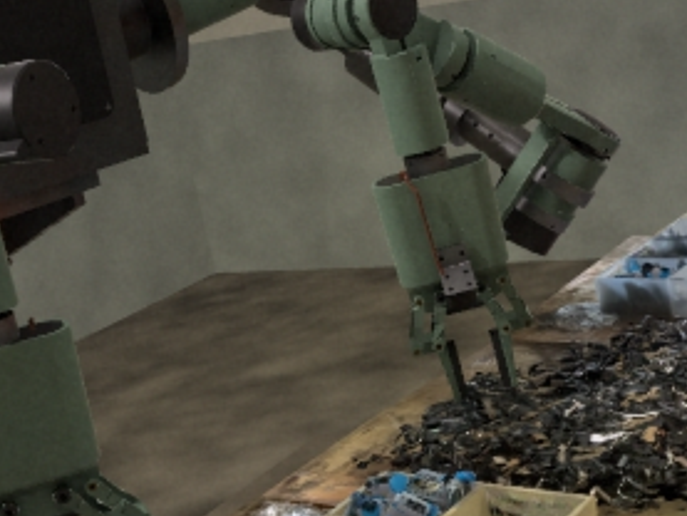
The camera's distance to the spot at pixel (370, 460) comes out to 1.182 metres.
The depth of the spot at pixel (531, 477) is 1.059 metres.
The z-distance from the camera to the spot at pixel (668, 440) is 1.021 metres.
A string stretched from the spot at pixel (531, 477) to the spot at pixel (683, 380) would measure 0.171 metres.
